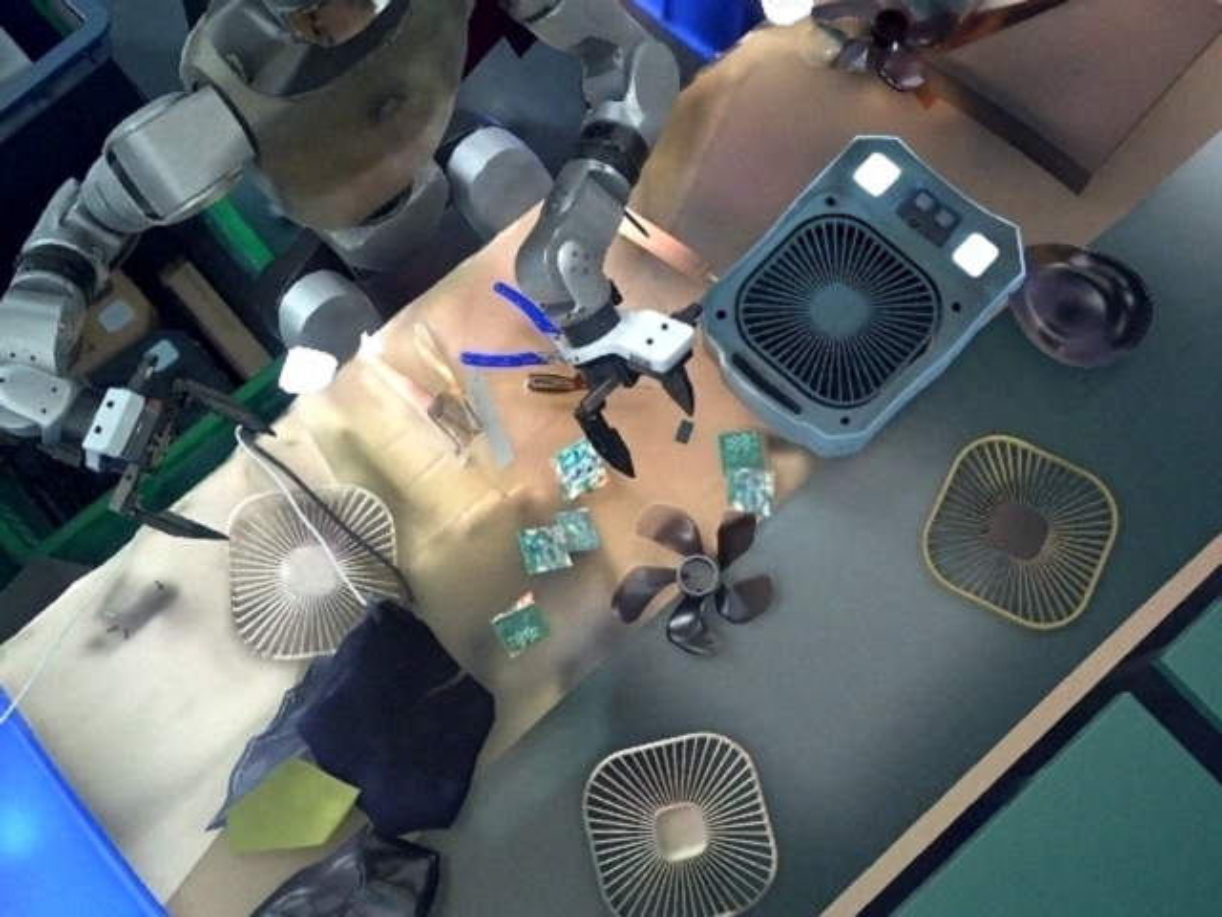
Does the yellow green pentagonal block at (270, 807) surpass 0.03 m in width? yes
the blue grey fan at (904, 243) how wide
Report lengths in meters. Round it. 0.3
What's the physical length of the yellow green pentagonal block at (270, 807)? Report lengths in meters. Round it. 0.1
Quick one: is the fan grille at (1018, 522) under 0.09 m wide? no
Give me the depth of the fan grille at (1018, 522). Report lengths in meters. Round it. 1.2
